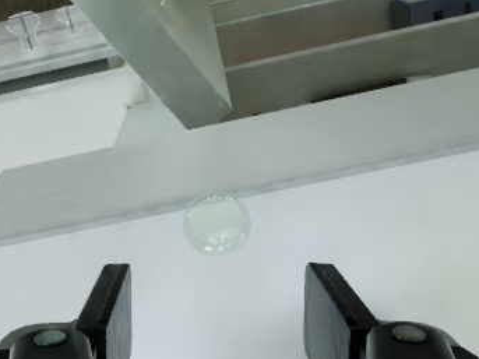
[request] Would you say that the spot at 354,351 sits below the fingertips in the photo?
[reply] Yes
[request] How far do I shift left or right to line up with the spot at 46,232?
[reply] Left 48 mm
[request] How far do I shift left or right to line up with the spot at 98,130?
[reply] Left 69 mm
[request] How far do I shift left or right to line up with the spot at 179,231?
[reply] Left 10 mm
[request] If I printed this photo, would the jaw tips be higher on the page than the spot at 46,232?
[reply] No
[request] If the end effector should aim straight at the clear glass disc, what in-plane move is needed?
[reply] Right 2 mm, up 12 mm
